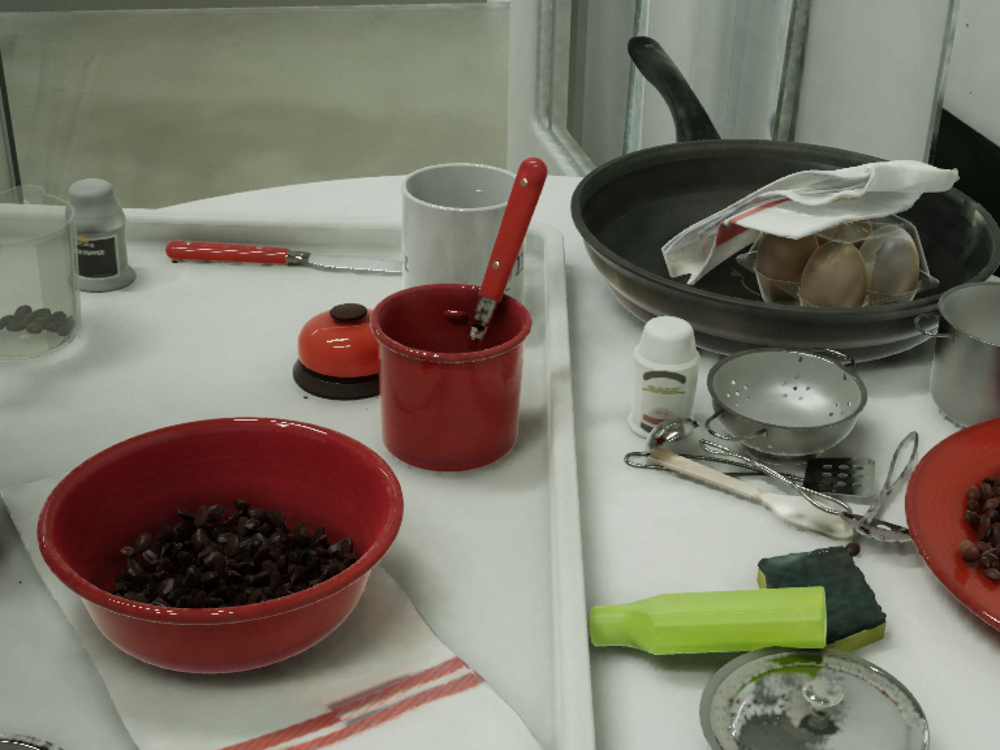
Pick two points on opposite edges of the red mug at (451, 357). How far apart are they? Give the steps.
True size ≈ 11.4 cm
Endpoints: (451, 283), (451, 472)
Size in the image = 472 - 283 = 189 px
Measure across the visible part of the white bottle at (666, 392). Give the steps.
True size ≈ 3.8 cm
Endpoints: (631, 389), (695, 395)
Size in the image = √((695 - 631)² + (395 - 389)²) = 64 px
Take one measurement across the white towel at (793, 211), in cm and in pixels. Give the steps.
True size ≈ 20.2 cm
Endpoints: (664, 256), (928, 164)
Size in the image = √((928 - 664)² + (256 - 164)²) = 280 px
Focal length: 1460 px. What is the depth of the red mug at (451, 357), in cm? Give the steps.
Depth = focal length × true size / size in the image = 1460 × 11.4 / 189 = 88.1 cm
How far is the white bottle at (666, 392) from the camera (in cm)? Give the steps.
Depth = focal length × true size / size in the image = 1460 × 3.8 / 64 = 86.7 cm
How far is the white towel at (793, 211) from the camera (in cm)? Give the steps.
Depth = focal length × true size / size in the image = 1460 × 20.2 / 280 = 105.3 cm
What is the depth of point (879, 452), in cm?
89.1
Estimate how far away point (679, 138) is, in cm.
120.5
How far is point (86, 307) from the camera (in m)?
0.971
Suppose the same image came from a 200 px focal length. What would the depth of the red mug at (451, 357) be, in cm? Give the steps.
Depth = focal length × true size / size in the image = 200 × 11.4 / 189 = 12.1 cm
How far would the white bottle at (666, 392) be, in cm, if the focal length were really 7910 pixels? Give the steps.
Depth = focal length × true size / size in the image = 7910 × 3.8 / 64 = 469.7 cm
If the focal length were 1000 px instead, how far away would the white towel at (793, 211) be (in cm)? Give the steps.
Depth = focal length × true size / size in the image = 1000 × 20.2 / 280 = 72.1 cm
